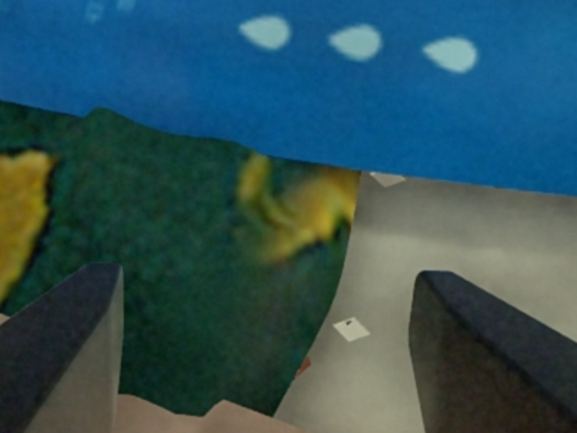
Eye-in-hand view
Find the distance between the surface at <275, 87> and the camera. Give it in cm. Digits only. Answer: 15
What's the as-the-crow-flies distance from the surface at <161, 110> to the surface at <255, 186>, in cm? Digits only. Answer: 2
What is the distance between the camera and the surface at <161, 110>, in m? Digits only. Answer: 0.15
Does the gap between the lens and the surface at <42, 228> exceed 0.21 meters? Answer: no
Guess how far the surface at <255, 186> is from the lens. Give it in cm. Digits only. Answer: 14
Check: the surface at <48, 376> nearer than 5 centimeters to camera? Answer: no
